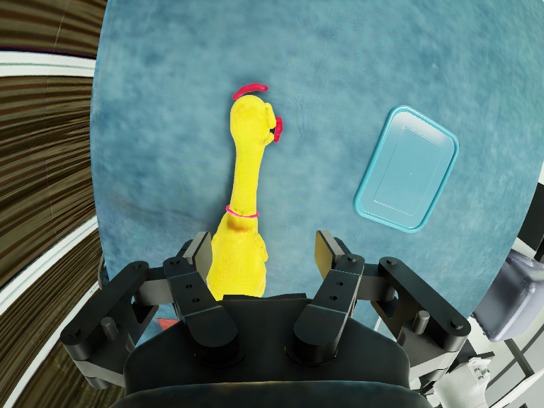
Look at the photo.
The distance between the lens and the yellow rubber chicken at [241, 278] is 255 millimetres.
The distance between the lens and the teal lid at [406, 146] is 242 millimetres.
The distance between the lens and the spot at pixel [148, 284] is 96 millimetres.
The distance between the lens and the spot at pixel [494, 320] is 392 millimetres.
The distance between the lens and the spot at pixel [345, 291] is 76 millimetres.
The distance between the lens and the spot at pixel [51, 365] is 519 millimetres.
